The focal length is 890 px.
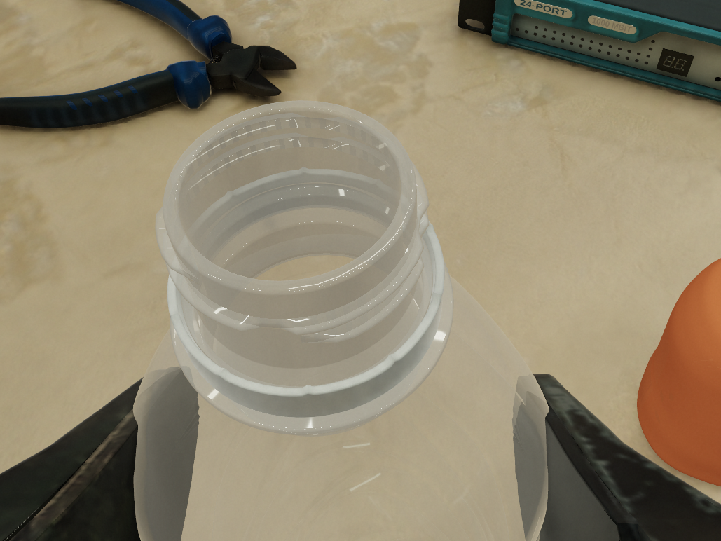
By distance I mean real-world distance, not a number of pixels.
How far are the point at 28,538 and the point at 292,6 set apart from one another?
0.457m

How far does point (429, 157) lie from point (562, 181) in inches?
2.60

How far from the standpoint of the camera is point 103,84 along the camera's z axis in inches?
18.70

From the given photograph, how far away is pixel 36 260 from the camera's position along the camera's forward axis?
1.346ft

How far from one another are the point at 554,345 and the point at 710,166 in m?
0.135

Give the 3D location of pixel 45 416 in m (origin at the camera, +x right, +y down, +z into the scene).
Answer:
(-0.127, 0.059, 0.366)

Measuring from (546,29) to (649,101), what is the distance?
6.6cm

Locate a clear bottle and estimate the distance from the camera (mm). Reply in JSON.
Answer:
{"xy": [286, 354], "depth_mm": 89}

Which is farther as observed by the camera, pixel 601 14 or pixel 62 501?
pixel 601 14

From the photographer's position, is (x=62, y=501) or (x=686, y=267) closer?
(x=62, y=501)

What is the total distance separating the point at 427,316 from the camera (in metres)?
0.094

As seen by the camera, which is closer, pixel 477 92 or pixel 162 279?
pixel 162 279

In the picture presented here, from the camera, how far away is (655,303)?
389mm

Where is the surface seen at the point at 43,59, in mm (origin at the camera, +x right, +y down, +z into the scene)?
(-172, -115, 487)

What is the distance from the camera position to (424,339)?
0.094 m

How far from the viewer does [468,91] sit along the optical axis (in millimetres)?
466

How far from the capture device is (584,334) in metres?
0.381

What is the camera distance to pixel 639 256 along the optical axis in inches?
15.89
